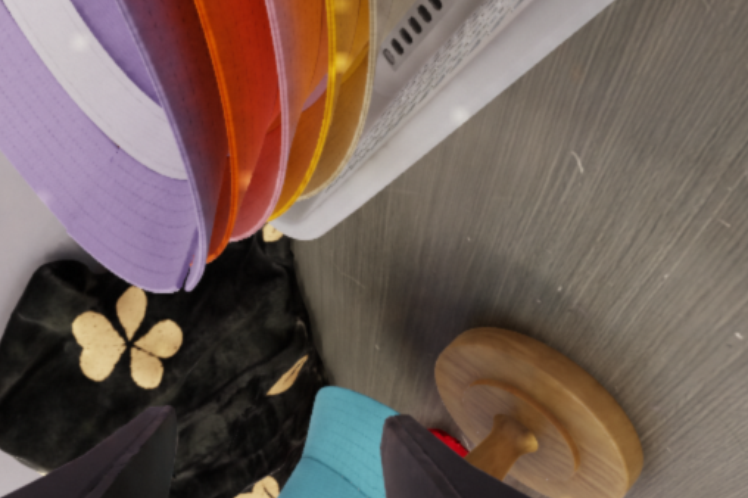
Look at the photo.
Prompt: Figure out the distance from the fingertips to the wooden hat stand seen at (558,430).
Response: approximately 0.322 meters

